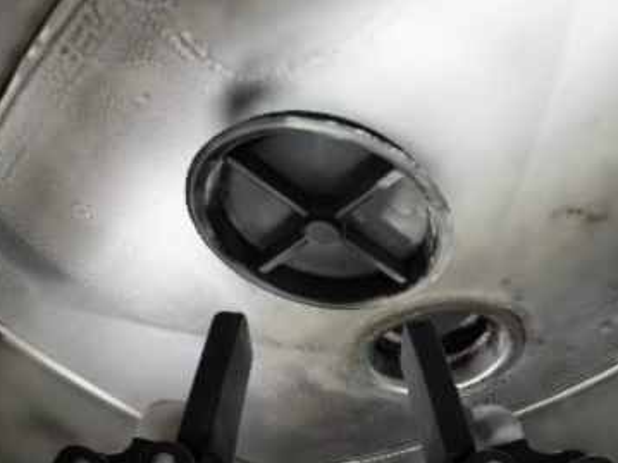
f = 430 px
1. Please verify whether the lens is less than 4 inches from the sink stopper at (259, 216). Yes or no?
No.
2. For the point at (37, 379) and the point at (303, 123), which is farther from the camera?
The point at (37, 379).
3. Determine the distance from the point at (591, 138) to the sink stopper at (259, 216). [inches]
5.5 inches.
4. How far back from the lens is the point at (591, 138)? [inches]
5.7 inches.
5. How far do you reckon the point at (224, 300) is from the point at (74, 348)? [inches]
5.8 inches.
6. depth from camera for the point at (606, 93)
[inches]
5.1 inches.
